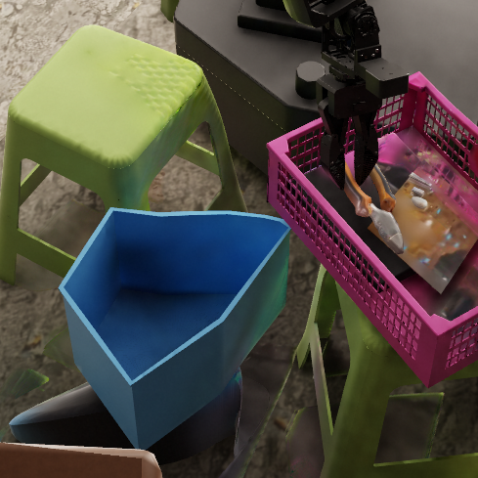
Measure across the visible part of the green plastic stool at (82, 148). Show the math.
Actual size ≈ 39.2 cm
Edge pixels: (2, 177), (216, 101)
Apparent size = sqrt((216 - 2)^2 + (177 - 101)^2) = 227 px
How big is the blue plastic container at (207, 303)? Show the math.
Actual size ≈ 35.4 cm
Edge pixels: (96, 393), (231, 211)
Apparent size = sqrt((231 - 96)^2 + (393 - 211)^2) = 227 px
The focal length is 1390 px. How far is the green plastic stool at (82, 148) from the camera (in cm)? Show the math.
Distance from the camera = focal length * actual size / apparent size = 1390 * 39.2 / 227 = 240.0 cm
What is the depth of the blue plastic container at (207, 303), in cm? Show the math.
Distance from the camera = focal length * actual size / apparent size = 1390 * 35.4 / 227 = 216.8 cm
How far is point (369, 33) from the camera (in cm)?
189.3
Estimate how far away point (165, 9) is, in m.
3.008
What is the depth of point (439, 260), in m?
2.004
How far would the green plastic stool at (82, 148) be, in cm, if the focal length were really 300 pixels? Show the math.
Distance from the camera = focal length * actual size / apparent size = 300 * 39.2 / 227 = 51.8 cm
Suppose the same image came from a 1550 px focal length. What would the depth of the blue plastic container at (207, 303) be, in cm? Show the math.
Distance from the camera = focal length * actual size / apparent size = 1550 * 35.4 / 227 = 241.7 cm
